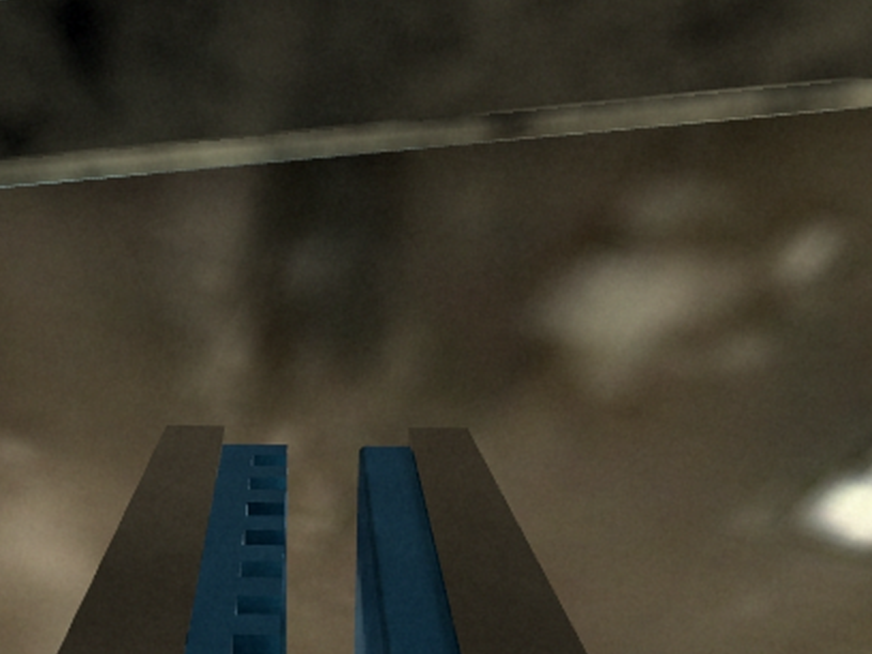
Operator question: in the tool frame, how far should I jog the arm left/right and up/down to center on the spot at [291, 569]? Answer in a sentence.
The sideways and vertical offset from the gripper's axis to the spot at [291, 569] is 0.2 centimeters to the left and 1.4 centimeters down.
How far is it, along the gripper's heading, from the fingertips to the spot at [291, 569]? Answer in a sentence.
The spot at [291, 569] lies ahead of the gripper tips, along the gripper axis, by 3.2 centimeters.
